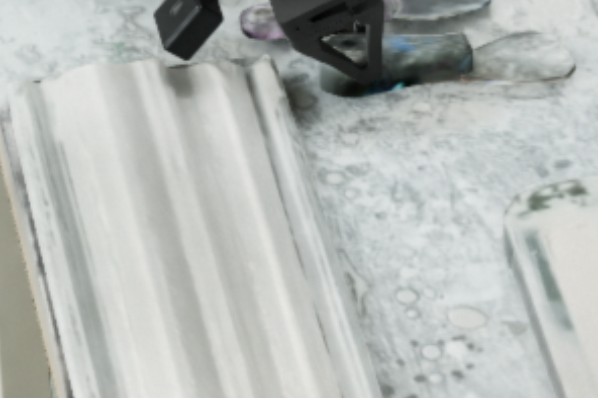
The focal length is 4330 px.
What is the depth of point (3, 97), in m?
2.90
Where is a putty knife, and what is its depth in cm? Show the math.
Pixel: (409, 59)
Endpoints: (319, 70), (569, 52)
Apparent span = sqrt((569 - 319)**2 + (70 - 52)**2) = 251 px
Physical span ~ 17.3 cm
Distance from the camera = focal length * physical span / apparent span = 4330 * 17.3 / 251 = 298.4 cm
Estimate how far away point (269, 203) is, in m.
2.77
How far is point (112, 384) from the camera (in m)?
2.62
